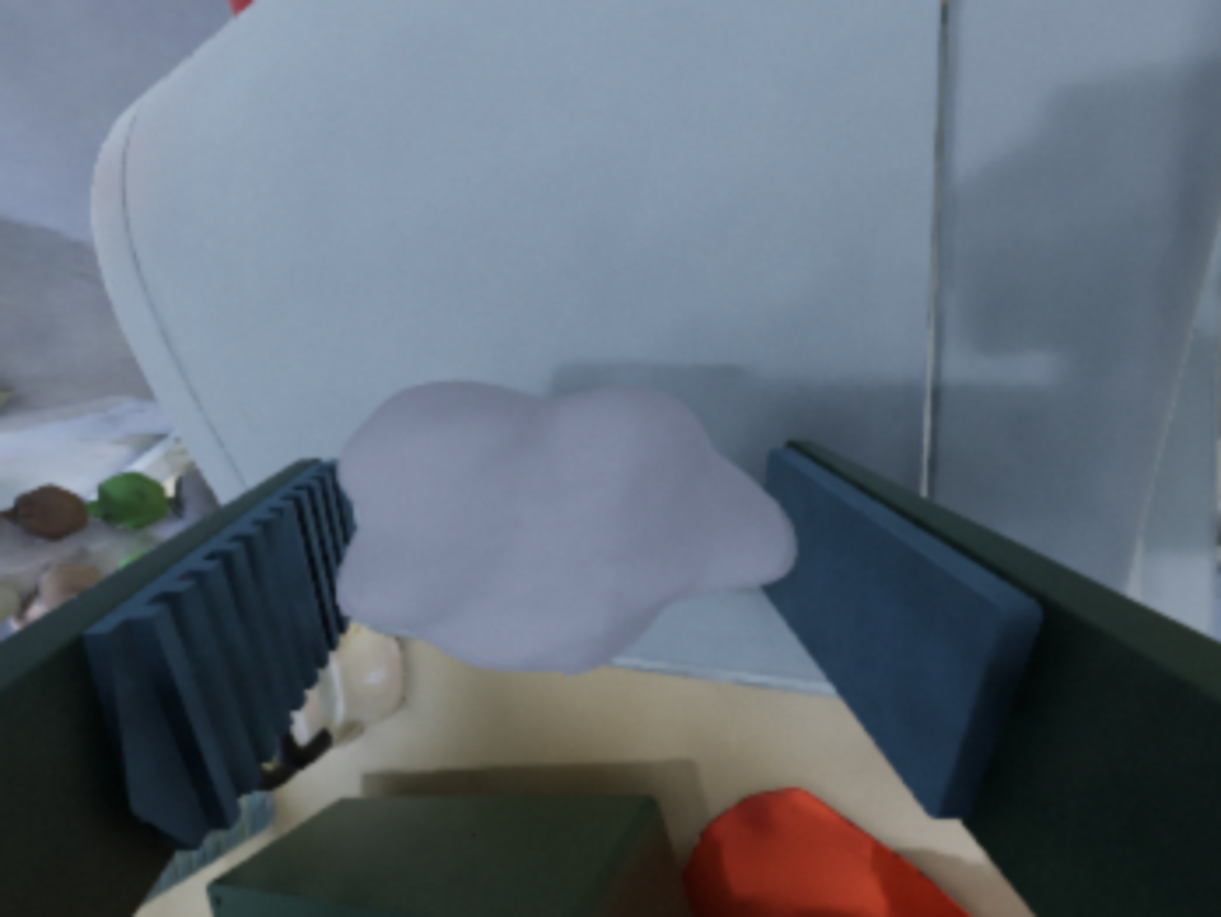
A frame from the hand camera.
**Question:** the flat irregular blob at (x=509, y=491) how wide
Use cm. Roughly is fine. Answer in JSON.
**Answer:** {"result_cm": 4}

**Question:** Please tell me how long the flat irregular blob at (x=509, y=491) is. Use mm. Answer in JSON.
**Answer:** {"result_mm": 60}

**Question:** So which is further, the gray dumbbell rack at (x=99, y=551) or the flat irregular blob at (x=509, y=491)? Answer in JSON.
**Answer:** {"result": "gray dumbbell rack"}

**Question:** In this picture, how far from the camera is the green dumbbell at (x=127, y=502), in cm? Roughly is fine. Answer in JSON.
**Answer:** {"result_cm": 75}

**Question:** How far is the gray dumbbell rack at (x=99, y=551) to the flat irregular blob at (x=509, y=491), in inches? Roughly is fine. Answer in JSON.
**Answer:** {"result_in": 36}

